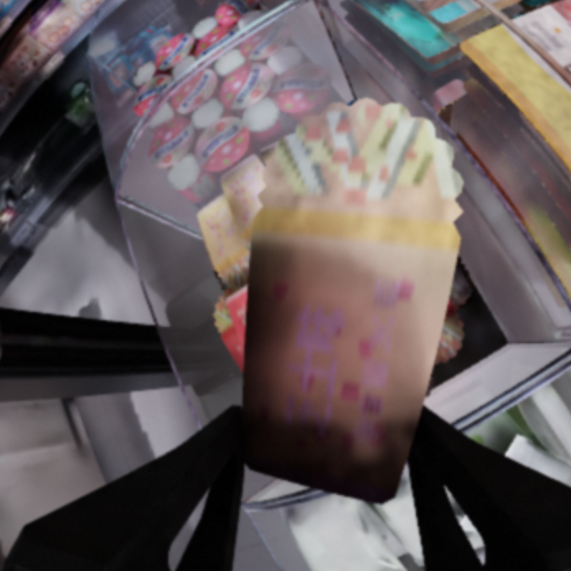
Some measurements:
| point (454, 175) camera distance (centimeters) | 9.0 |
| the white packet seen at (349, 568) depth estimate (centimeters) | 24.3 |
| point (89, 205) or point (367, 273) farther away | point (89, 205) |
| 3D distance between the white packet seen at (349, 568) and point (122, 339) (centimeters) | 52.9 |
| point (375, 141) z-depth (centimeters) | 9.9 |
| direct distance point (472, 467)–point (367, 273) (centimeters) | 5.5 |
| distance between point (370, 416) and point (375, 141) (centimeters) | 7.4 |
| dist point (89, 205) to point (454, 175) (centimeters) | 183.1 |
